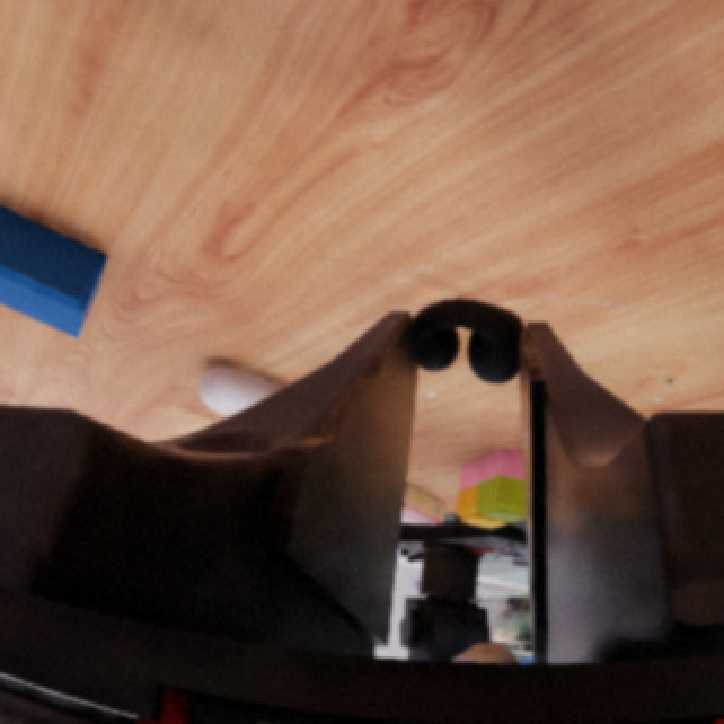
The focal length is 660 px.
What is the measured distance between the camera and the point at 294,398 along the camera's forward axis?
9.7 centimetres

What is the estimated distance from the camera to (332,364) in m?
0.111

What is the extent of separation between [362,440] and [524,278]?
168 mm

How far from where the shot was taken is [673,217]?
0.196 m

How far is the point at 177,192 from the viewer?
24.5 cm

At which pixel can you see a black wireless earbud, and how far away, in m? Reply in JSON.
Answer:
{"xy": [436, 348], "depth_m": 0.144}

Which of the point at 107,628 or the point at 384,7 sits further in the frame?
the point at 384,7

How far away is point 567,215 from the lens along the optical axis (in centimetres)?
20.9

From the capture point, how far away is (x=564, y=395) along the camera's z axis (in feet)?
0.306

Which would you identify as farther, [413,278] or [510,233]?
[413,278]

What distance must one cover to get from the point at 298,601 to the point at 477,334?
0.254 ft

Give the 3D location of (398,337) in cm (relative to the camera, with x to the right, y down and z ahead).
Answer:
(0.7, -0.5, 12.6)

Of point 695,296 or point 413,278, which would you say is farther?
point 413,278

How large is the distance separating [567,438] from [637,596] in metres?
0.042

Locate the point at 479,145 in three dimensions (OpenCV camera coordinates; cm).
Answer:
(3.4, -6.5, 18.9)

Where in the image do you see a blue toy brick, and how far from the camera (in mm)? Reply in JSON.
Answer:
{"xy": [55, 260], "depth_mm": 285}

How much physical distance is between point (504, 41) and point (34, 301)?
0.244 meters

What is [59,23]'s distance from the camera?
0.575ft

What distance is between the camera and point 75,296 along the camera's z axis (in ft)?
0.938
